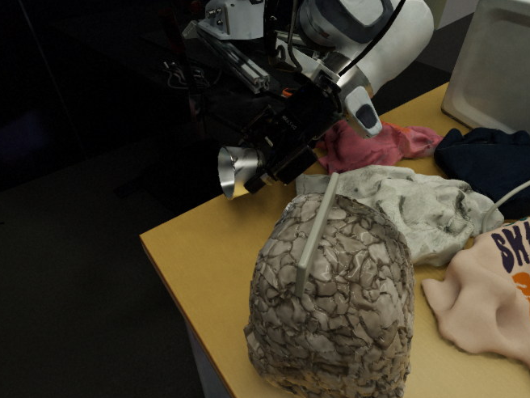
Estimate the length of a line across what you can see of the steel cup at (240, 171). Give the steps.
Actual size: about 7.0 cm
Edges: (238, 196), (243, 147)
Size in pixels = sqrt((243 - 238)^2 + (196 - 147)^2) = 49 px
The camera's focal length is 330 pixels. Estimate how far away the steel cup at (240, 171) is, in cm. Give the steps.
Distance from the camera = focal length * actual size / size in pixels = 330 * 7.0 / 49 = 47.1 cm
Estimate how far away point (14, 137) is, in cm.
148.9
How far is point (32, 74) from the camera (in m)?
1.422
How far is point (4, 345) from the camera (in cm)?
102.9
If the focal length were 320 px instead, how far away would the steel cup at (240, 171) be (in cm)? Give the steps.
Distance from the camera = focal length * actual size / size in pixels = 320 * 7.0 / 49 = 45.7 cm
